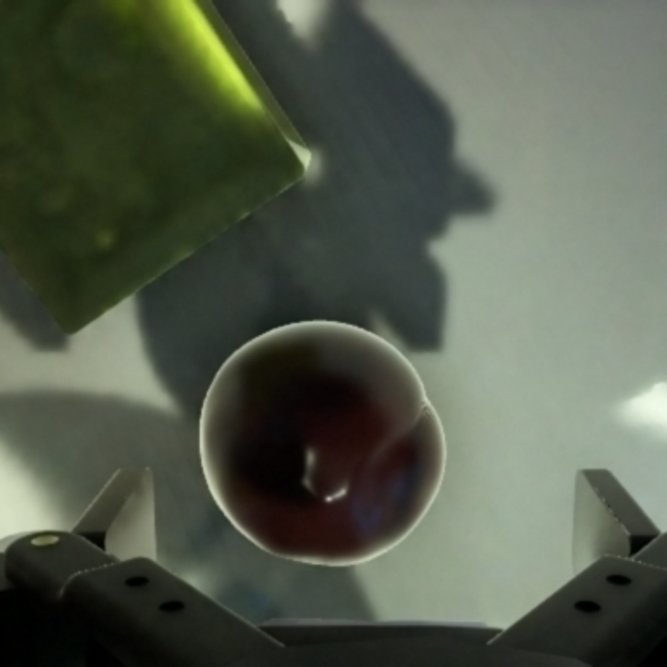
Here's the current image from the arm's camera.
How deep is pixel (560, 99) relative to the fingertips, in the gripper's pointing direction?
=> 3 cm.
Left or right of the gripper: pixel (560, 99)?
=> Right.
